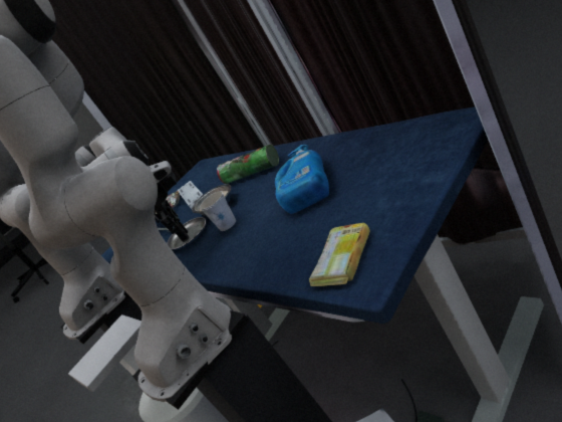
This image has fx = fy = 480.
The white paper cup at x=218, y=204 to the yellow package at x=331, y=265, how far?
That's roughly 45.8 cm.
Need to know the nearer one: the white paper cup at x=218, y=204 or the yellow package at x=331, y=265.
Closer: the yellow package
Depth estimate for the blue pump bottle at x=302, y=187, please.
It's roughly 110.0 cm from the lens.
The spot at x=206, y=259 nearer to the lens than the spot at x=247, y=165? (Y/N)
Y
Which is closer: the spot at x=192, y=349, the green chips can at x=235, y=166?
The spot at x=192, y=349 sits closer.
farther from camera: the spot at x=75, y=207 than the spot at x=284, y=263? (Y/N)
N
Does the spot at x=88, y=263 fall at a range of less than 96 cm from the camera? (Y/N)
N
